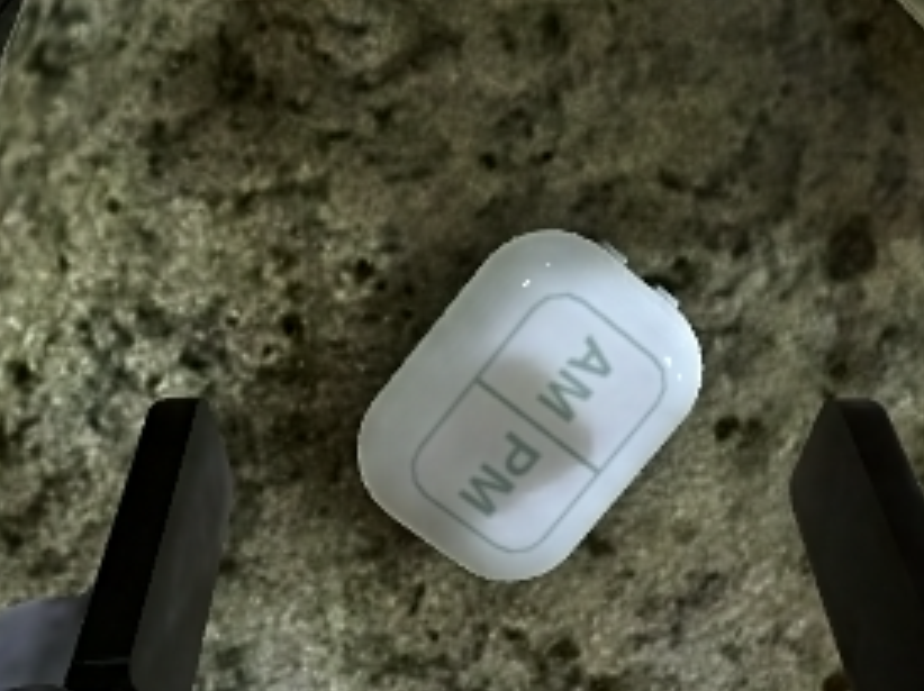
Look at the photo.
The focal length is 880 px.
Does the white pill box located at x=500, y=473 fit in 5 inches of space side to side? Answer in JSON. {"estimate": true}
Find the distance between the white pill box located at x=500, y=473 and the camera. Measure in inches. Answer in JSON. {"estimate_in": 5.8}
